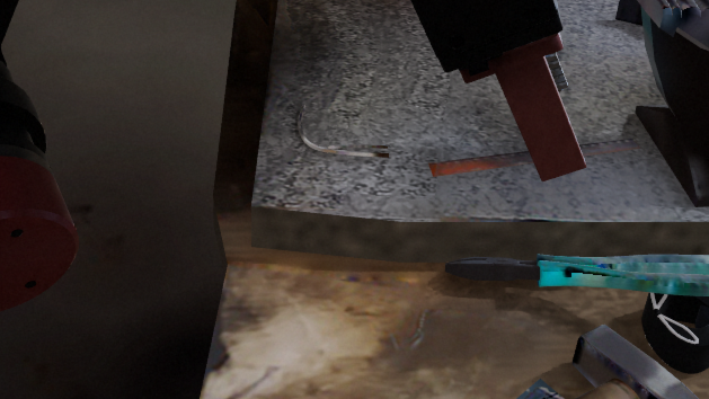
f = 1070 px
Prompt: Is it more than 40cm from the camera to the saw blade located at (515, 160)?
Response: yes

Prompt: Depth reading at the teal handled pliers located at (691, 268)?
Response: 63.6cm

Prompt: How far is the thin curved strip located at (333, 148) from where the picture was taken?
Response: 67.3cm

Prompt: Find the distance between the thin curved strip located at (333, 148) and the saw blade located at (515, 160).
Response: 11.6cm

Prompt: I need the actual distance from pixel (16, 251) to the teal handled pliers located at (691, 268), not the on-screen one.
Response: 41.0cm

